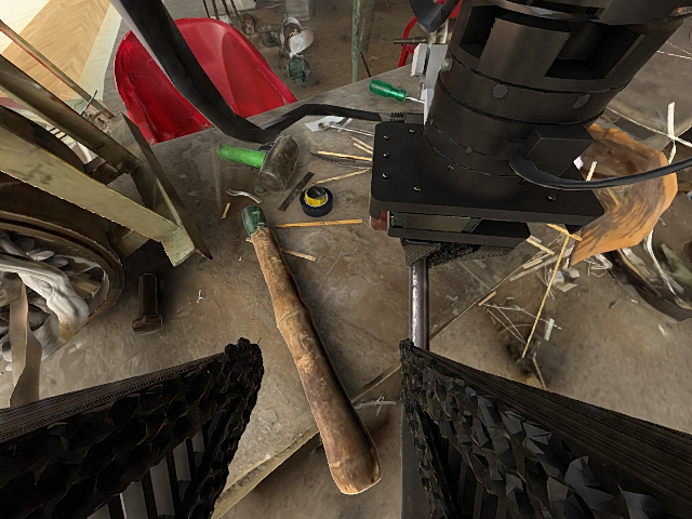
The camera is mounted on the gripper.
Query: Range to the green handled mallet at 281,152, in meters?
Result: Roughly 0.375 meters.
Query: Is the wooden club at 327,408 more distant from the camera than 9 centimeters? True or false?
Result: True.
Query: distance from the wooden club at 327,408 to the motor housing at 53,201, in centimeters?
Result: Roughly 32.2 centimeters.
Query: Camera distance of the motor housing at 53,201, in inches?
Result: Roughly 8.0 inches.
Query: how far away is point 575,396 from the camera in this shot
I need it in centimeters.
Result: Roughly 46.7 centimeters.
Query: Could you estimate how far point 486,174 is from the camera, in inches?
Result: Roughly 3.4 inches.
